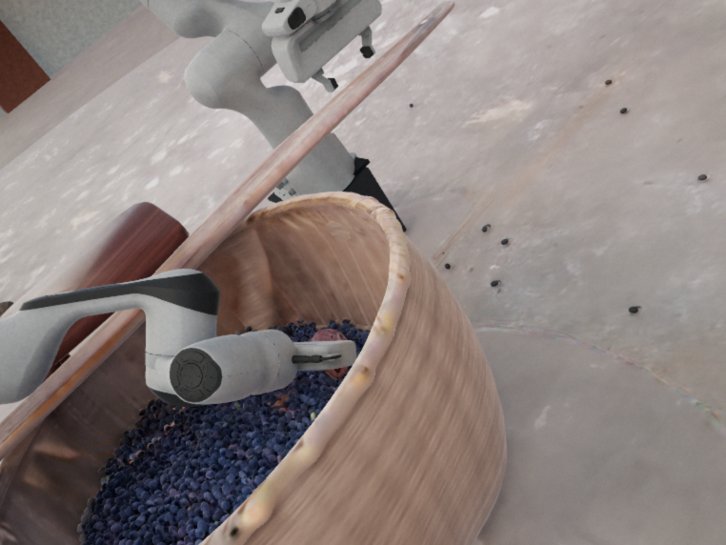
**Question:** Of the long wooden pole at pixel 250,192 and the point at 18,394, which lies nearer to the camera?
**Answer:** the point at 18,394

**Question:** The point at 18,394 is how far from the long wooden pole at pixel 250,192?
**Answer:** approx. 44.5 centimetres

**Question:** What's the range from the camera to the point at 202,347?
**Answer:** approx. 95.5 centimetres

